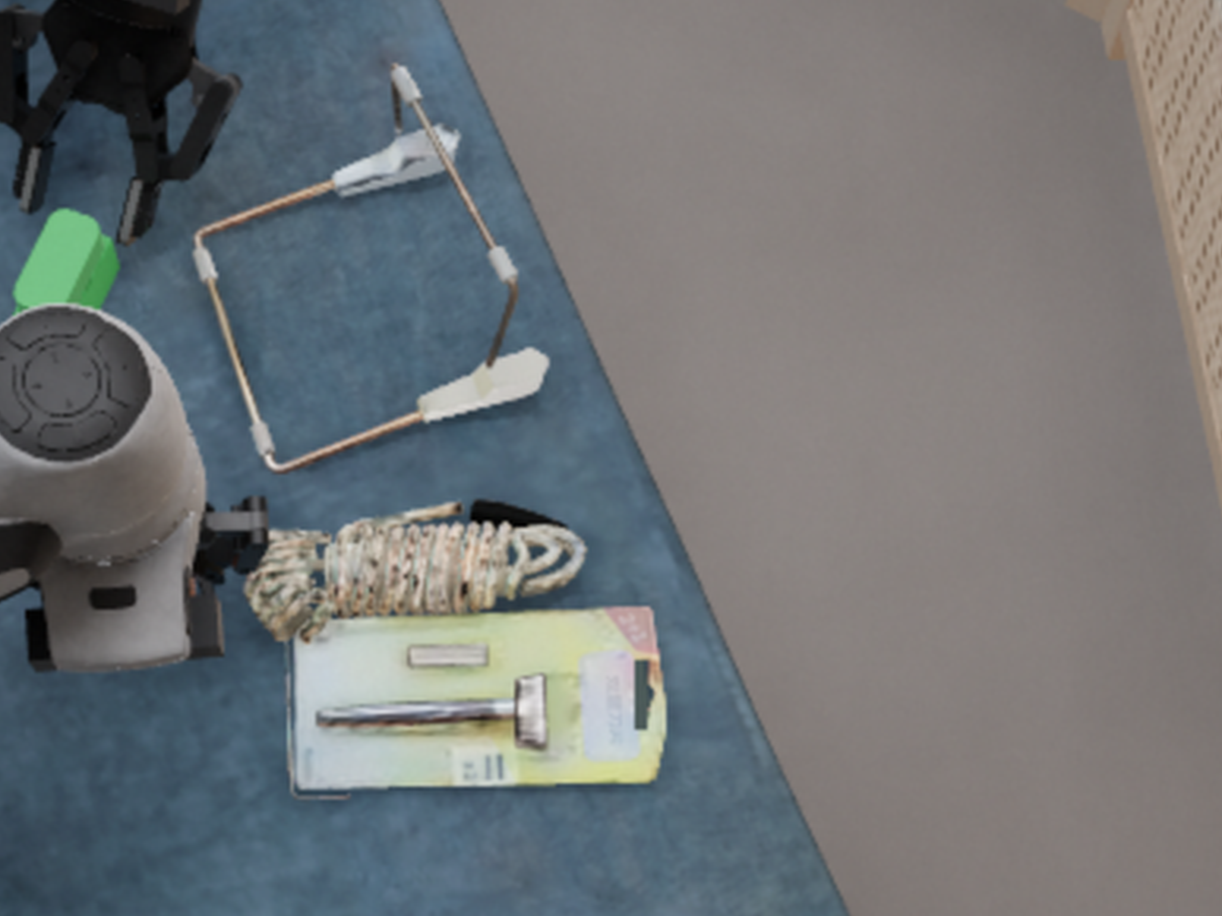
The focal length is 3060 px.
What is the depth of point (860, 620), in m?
2.382
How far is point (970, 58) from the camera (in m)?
2.519
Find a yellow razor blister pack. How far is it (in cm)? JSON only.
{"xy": [405, 677], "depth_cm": 159.7}
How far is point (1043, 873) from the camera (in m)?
2.317
